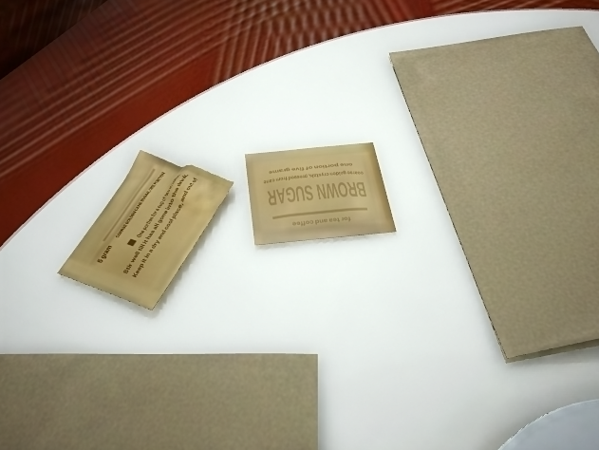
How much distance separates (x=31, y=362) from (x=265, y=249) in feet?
0.34

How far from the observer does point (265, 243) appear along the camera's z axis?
248mm

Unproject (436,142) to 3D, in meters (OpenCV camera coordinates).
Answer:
(0.065, -0.039, 0.271)

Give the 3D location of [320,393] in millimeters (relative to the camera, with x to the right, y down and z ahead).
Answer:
(8, 64, 218)

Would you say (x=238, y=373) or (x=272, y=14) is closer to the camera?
(x=238, y=373)

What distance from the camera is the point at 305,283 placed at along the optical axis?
0.24 metres

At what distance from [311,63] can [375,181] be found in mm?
82

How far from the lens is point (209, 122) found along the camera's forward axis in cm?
28.5

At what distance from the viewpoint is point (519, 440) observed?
163 millimetres

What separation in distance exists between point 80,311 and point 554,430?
0.18 meters

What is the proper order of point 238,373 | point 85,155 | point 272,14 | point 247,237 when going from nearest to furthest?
1. point 238,373
2. point 247,237
3. point 85,155
4. point 272,14

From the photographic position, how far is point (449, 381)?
218mm

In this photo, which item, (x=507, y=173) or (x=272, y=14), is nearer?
(x=507, y=173)

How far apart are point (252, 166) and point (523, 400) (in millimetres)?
151

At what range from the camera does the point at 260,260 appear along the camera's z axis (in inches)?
9.71

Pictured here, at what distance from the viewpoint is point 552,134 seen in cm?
27.0

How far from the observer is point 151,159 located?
0.27m

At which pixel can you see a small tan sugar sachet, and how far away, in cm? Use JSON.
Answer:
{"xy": [346, 178], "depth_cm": 26.1}
